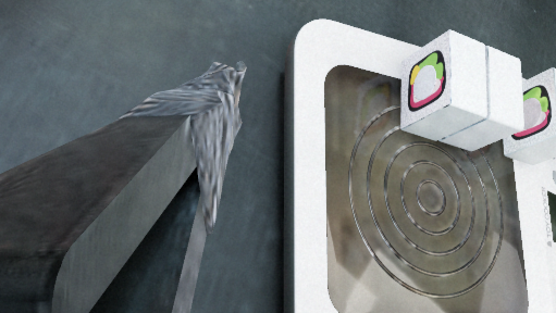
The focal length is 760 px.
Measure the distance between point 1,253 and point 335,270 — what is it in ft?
0.773

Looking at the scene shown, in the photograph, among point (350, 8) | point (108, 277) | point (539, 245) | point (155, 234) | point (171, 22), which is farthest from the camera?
point (350, 8)

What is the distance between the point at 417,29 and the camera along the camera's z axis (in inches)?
16.46

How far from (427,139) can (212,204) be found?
0.233 meters

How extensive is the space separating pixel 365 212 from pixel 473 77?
76 millimetres

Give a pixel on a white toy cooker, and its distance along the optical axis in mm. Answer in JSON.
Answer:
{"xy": [451, 234], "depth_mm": 343}

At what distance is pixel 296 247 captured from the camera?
0.303 metres

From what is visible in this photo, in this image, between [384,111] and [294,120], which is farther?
[384,111]

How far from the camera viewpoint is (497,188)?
36.6cm

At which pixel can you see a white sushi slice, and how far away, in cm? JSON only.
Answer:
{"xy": [510, 119], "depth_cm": 33.0}

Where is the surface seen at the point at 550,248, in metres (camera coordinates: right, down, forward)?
(0.137, 0.047, 0.374)

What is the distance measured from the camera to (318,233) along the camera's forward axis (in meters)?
0.309

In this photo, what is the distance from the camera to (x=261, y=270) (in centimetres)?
33.0

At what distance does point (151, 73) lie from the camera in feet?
1.086

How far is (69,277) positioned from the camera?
8.1 cm

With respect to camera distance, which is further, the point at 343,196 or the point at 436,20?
the point at 436,20

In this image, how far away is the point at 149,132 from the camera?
0.380 feet

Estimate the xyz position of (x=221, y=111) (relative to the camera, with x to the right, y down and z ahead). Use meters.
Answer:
(-0.009, -0.008, 0.128)

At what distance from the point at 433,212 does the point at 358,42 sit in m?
0.085
